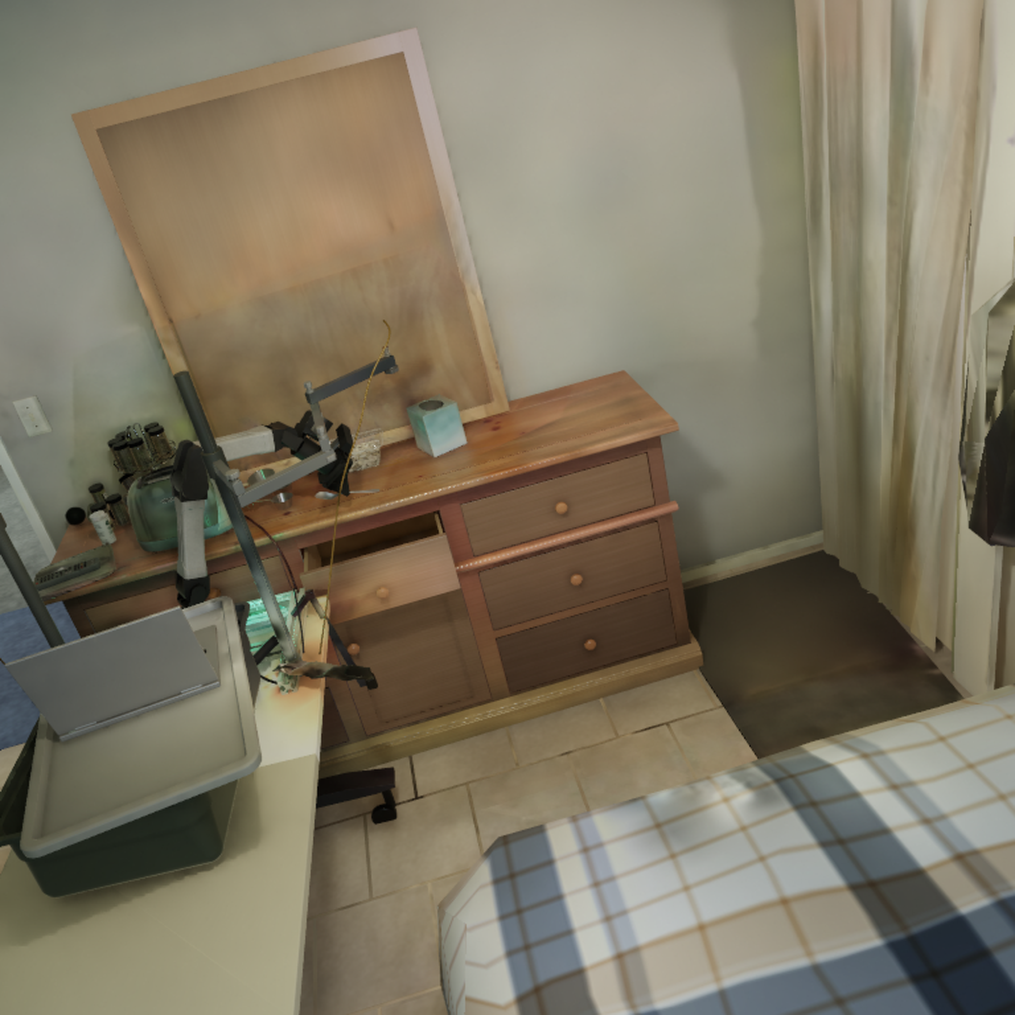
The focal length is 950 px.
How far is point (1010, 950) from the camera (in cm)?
128.2
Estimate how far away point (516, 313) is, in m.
2.914
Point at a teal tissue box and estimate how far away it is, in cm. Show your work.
Location: (440, 418)
Edges: (413, 432), (460, 419)
Apparent size = sqrt((460 - 413)**2 + (432 - 419)**2) = 49 px
Actual size ~ 14.7 cm
Distance = focal length * actual size / apparent size = 950 * 14.7 / 49 = 285.0 cm
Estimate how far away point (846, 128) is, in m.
2.554
